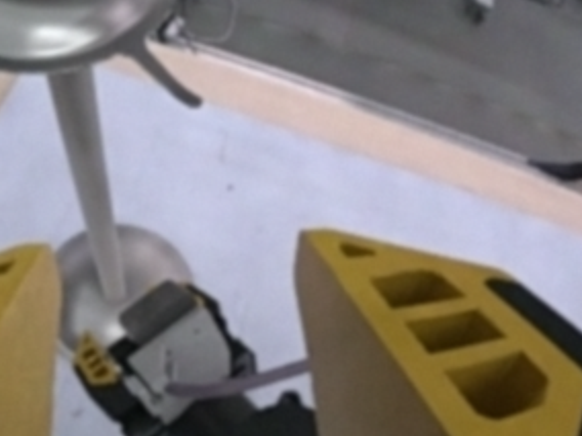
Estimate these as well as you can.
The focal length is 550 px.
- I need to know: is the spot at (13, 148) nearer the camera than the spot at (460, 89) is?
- Yes
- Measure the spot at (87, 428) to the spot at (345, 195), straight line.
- 0.349 m
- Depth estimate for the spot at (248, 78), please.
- 0.658 m
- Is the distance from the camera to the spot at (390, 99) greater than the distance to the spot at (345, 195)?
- Yes
